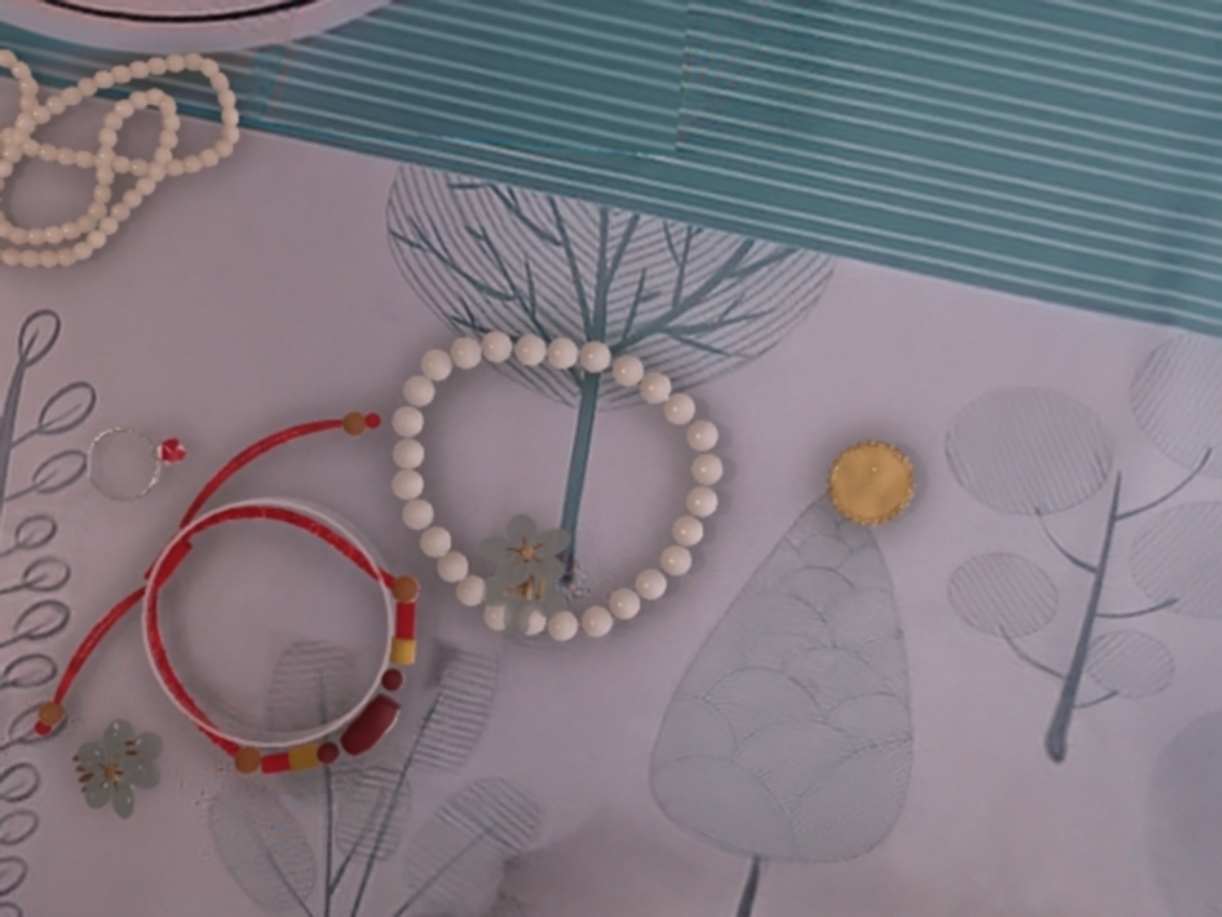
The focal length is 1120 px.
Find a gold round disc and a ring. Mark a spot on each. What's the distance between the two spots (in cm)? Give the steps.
Gold round disc: pixel (873, 488), depth ≈ 25.9 cm
Ring: pixel (167, 455), depth ≈ 26.0 cm
Offset in the image plane ≈ 16.4 cm
Depth offset = 26.0 − 25.9 = 0.1 cm
Total distance = √(offset in the image plane² + depth offset²) = √(16.4² + 0.1²) = 16.4 cm
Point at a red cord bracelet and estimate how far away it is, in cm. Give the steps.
Position in the image: (365, 725)
Opposite edges: (168, 543), (395, 721)
Apparent size = √((395 − 168)² + (721 − 543)²) = 288 px
Actual size ≈ 6.8 cm
Distance from the camera = focal length × actual size / apparent size = 1120 × 6.8 / 288 = 26.4 cm
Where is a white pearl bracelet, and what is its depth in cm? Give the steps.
Position in the image: (466, 354)
Opposite edges: (402, 392), (504, 334)
Apparent size = √((504 − 402)² + (392 − 334)²) = 117 px
Actual size ≈ 2.7 cm
Distance from the camera = focal length × actual size / apparent size = 1120 × 2.7 / 117 = 25.8 cm
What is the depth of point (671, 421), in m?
0.260
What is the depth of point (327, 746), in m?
0.261
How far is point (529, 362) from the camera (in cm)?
25.8
